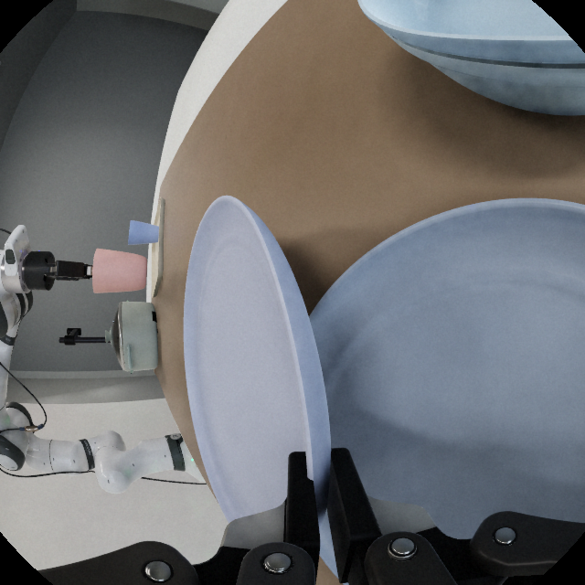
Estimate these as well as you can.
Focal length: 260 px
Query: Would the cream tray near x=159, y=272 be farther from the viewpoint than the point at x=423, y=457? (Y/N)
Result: Y
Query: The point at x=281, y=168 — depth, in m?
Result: approx. 0.186 metres
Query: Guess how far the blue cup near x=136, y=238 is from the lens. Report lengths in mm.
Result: approx. 727 millimetres
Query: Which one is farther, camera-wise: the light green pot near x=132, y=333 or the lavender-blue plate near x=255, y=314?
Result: the light green pot
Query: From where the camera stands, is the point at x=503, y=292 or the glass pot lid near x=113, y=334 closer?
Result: the point at x=503, y=292
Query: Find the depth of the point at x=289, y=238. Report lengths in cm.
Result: approx. 17.5 centimetres
